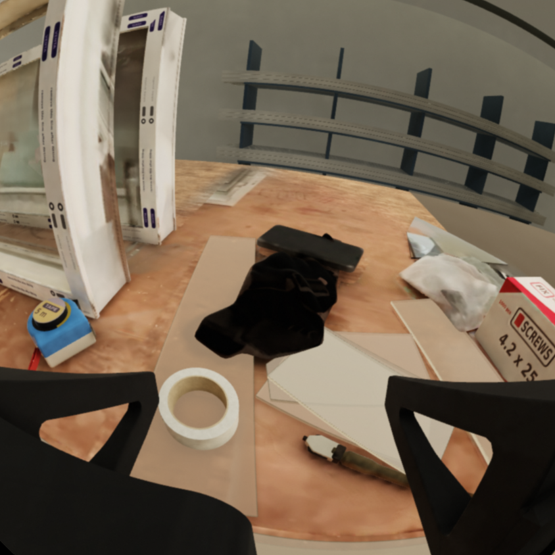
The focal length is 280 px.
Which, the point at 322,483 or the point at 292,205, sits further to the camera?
the point at 292,205

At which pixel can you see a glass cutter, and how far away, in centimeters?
(334,454), 16.8 centimeters

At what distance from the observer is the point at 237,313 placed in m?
0.265

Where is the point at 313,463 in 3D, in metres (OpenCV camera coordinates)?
(0.024, 0.133, 0.170)

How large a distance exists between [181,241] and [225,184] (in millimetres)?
349

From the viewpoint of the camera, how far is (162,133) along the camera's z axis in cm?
34.0

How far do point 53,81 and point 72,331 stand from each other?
0.212 meters

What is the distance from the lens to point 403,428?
79mm

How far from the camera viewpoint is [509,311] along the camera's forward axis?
9.19 inches

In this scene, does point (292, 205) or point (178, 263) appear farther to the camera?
point (292, 205)

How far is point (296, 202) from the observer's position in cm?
63.9

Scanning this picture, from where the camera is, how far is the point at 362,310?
1.058 ft

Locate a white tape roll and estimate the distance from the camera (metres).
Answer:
[194, 375], 0.199 metres

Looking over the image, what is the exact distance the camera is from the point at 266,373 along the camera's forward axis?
0.238 metres

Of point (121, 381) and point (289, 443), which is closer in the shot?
point (121, 381)

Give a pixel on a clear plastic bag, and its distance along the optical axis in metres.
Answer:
[464, 300], 0.308 metres

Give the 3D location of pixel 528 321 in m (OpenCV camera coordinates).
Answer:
(0.256, 0.053, 0.204)

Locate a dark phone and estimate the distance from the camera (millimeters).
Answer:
(343, 252), 380 millimeters

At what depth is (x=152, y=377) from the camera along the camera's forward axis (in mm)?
97

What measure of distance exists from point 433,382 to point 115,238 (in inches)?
12.52

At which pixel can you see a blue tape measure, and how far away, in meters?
(67, 335), 0.201 meters

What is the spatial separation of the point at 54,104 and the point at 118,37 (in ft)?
0.339
